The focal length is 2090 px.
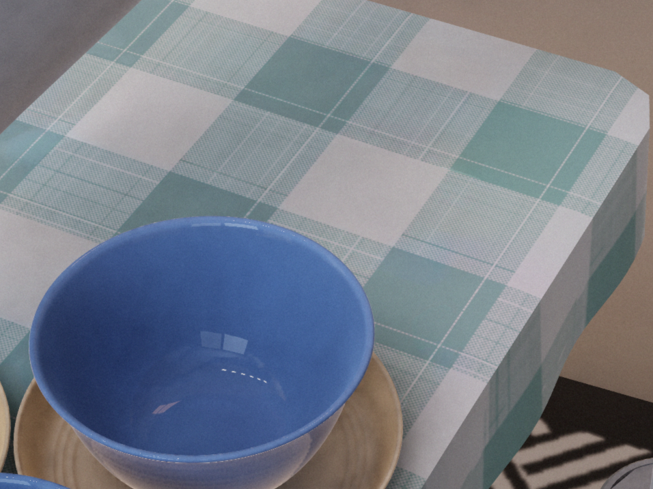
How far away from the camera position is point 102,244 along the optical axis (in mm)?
1077

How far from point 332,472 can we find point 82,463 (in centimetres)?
13.0

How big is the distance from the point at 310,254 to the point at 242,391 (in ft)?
0.29

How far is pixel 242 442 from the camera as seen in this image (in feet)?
3.56

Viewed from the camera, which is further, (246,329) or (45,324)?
(246,329)

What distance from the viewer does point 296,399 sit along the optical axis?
1.09m

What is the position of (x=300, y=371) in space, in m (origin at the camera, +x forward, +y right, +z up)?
(1.096, -0.013, -0.067)

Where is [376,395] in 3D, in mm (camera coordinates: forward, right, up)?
(1101, 26, -80)

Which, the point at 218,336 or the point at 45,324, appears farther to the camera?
the point at 218,336

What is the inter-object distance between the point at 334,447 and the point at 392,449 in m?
0.04

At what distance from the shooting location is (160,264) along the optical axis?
109.5 centimetres

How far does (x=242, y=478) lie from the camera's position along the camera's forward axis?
3.277ft

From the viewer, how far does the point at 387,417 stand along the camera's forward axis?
1.09 meters

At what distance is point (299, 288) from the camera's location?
1088 millimetres

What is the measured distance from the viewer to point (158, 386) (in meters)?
1.11

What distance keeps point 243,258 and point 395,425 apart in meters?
0.12

